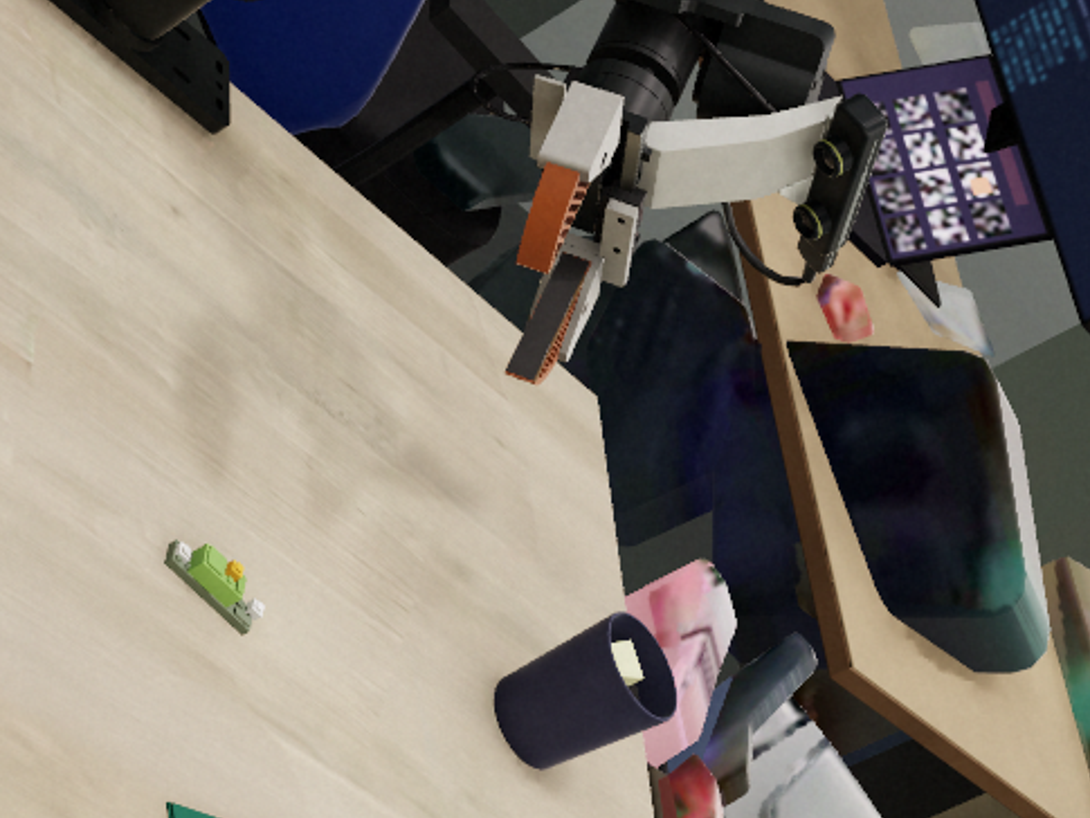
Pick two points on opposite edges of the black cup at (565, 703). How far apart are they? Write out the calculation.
Real size ~ 11.3 cm
Edge pixels: (503, 735), (664, 655)
Size in pixels = sqrt((664 - 503)**2 + (735 - 655)**2) = 180 px
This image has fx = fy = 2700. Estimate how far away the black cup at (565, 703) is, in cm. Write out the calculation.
Depth = focal length * real size / size in pixels = 2700 * 11.3 / 180 = 169.5 cm
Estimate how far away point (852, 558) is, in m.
2.494
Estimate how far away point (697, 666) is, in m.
2.063
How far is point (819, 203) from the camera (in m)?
1.542
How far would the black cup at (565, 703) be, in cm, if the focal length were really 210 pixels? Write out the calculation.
Depth = focal length * real size / size in pixels = 210 * 11.3 / 180 = 13.2 cm
